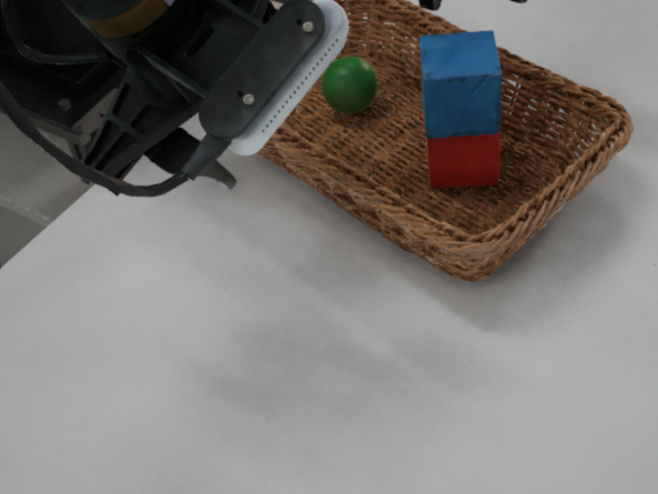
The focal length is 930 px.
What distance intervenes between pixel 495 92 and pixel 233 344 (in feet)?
0.778

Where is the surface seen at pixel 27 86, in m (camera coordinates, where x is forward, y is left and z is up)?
(0.712, 0.231, 0.123)

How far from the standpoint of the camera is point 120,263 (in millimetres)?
668

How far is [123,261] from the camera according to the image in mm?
670

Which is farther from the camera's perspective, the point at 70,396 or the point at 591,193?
the point at 591,193

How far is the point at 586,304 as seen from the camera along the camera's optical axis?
2.004 feet

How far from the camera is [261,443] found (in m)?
0.559

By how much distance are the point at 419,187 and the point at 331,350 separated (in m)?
0.145

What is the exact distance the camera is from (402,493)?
1.737 ft

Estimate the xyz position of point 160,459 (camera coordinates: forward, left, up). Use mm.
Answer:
(557, 101, -127)

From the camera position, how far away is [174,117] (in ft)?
1.609

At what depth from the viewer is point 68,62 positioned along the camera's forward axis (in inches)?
18.64

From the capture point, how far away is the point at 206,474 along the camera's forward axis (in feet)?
1.796

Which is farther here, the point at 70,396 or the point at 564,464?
the point at 70,396

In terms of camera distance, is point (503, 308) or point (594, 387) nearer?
point (594, 387)

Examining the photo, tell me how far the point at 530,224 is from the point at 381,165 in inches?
5.97

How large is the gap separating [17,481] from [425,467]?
0.794 ft
